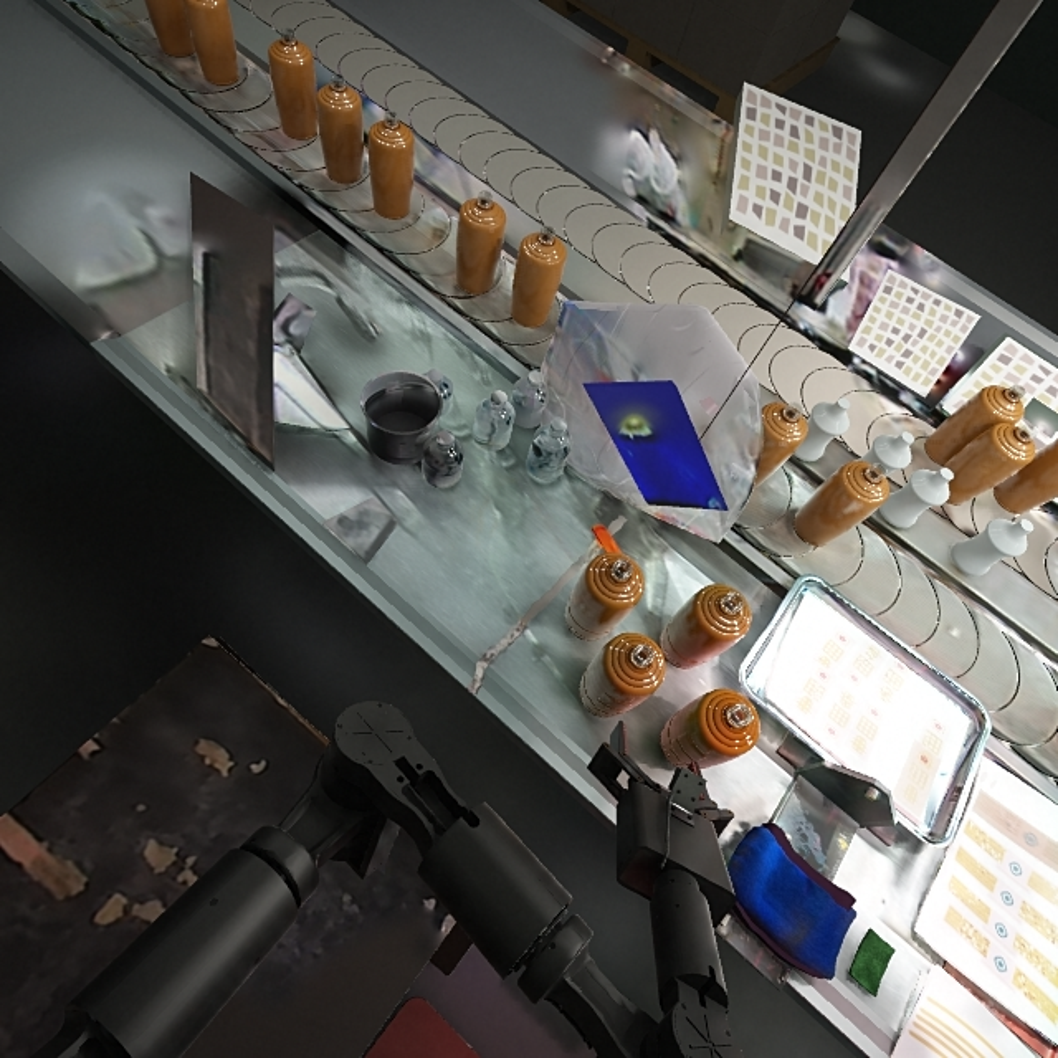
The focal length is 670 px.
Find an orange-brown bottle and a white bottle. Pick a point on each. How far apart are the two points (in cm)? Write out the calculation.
Orange-brown bottle: at (1002, 448), depth: about 112.9 cm
White bottle: at (1009, 539), depth: about 109.9 cm
Difference in the image plane: about 15.3 cm
Depth difference = 112.9 - 109.9 = 3.0 cm
Distance = sqrt(difference in the image plane^2 + depth difference^2) = sqrt(15.3^2 + 3.0^2) = 15.6 cm
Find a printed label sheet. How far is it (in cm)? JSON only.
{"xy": [872, 691], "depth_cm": 101.7}
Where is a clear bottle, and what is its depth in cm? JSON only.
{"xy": [549, 460], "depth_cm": 109.3}
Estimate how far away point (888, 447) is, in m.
1.149
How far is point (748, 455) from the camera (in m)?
0.986
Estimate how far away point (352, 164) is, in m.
1.351
